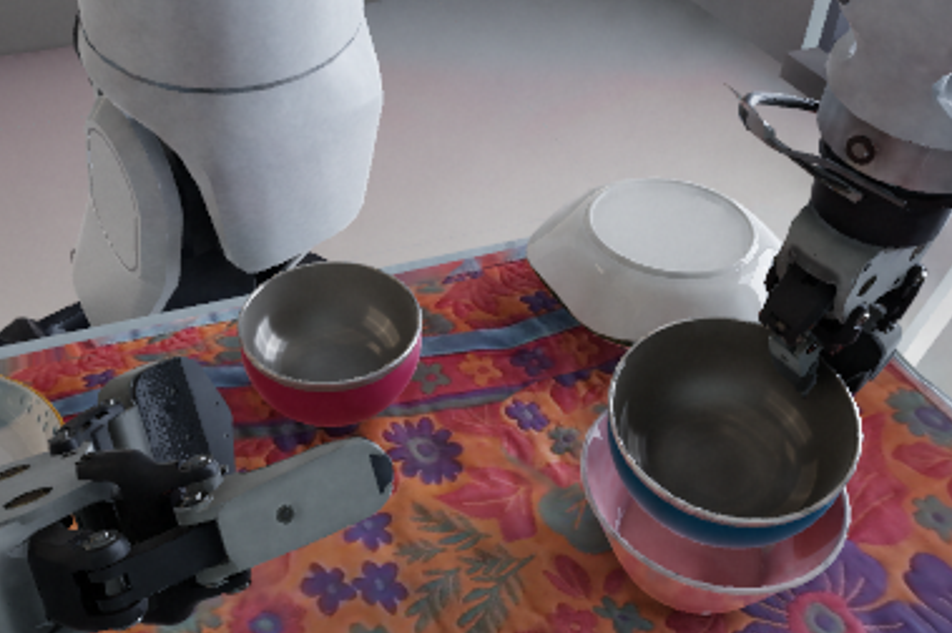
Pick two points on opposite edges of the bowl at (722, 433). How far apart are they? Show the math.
True size ≈ 12.4 cm
Edge pixels: (608, 432), (860, 432)
Apparent size = 860 - 608 = 252 px
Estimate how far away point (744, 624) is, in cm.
51.8
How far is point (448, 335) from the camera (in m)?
0.706
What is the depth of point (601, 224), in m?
0.689
